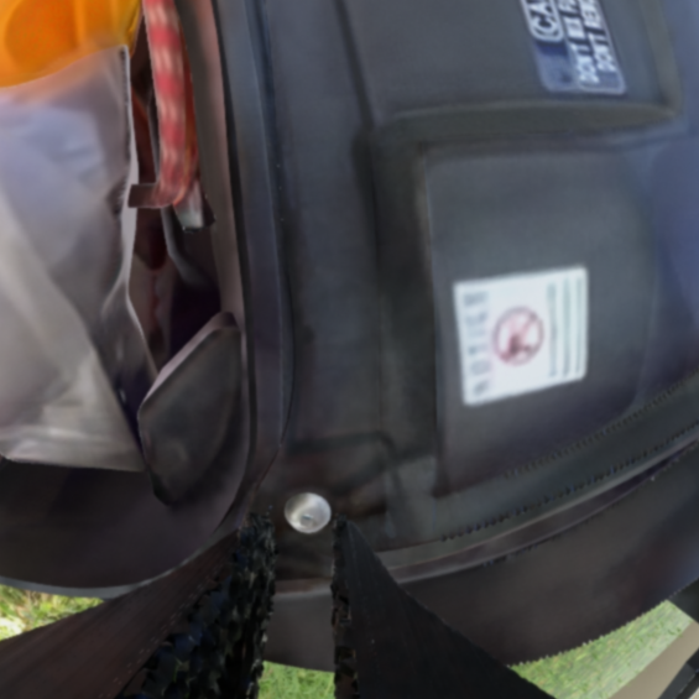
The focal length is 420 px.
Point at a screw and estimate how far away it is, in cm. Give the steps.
Pixel: (306, 520)
Endpoints: (284, 512), (330, 512)
Span in pixels = 330 − 284 = 46 px
Actual span ≈ 1.1 cm
Distance from the camera = focal length × actual span / span in pixels = 420 × 1.1 / 46 = 10.0 cm
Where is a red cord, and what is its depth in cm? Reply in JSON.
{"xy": [176, 95], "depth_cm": 11.4}
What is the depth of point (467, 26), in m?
0.08
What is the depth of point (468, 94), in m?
0.08
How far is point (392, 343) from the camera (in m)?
0.09
